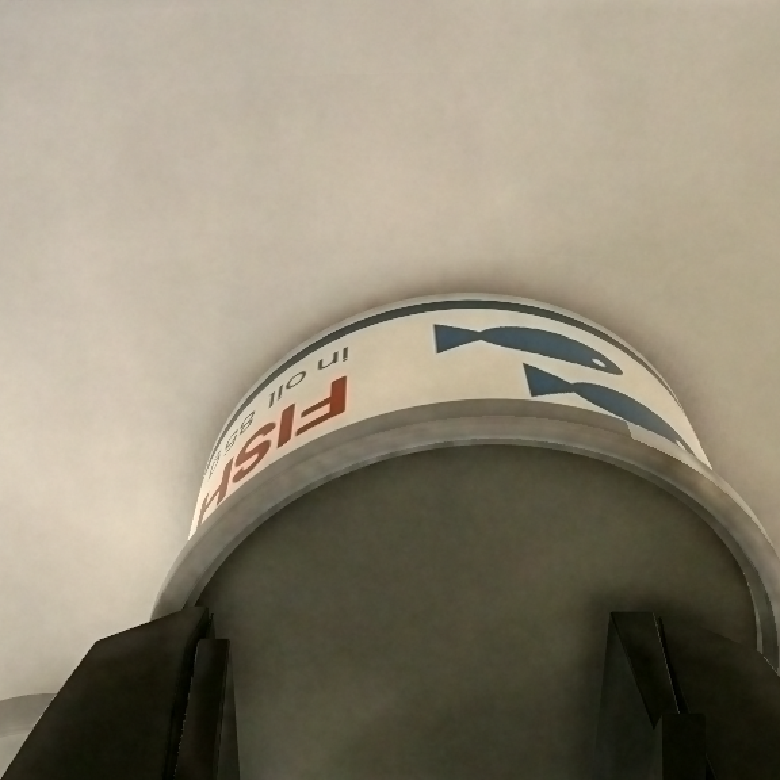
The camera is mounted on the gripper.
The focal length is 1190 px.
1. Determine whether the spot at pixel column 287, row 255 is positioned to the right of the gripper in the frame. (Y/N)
N
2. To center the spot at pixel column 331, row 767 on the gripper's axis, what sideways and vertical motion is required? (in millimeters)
left 9 millimeters and down 16 millimeters
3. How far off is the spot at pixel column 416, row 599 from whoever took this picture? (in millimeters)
116 millimeters
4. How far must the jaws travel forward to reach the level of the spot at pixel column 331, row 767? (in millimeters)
10 millimeters
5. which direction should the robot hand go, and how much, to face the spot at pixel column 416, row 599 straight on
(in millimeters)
left 0 millimeters and up 5 millimeters
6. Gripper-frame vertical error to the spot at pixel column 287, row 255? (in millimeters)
up 30 millimeters
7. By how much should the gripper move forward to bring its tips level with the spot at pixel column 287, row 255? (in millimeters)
39 millimeters
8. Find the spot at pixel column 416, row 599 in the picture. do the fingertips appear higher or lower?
lower
